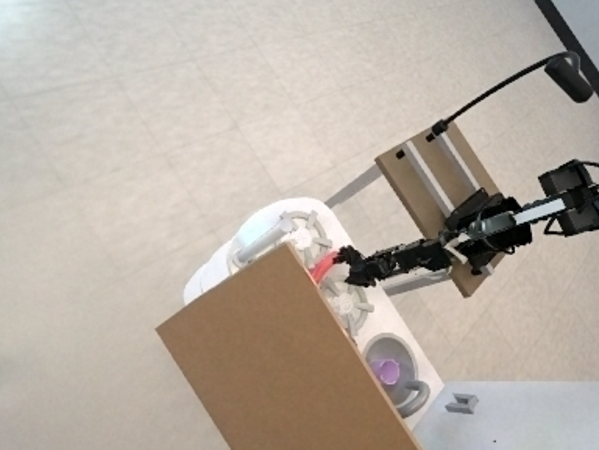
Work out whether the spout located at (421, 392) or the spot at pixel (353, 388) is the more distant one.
spout located at (421, 392)
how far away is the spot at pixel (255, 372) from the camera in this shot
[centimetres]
73.3
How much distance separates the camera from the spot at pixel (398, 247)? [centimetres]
65.7
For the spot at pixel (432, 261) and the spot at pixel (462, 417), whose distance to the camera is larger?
spot at pixel (462, 417)
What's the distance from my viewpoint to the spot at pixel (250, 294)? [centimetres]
60.8
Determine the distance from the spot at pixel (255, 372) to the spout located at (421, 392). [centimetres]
30.7
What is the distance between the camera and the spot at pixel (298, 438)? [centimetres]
72.1
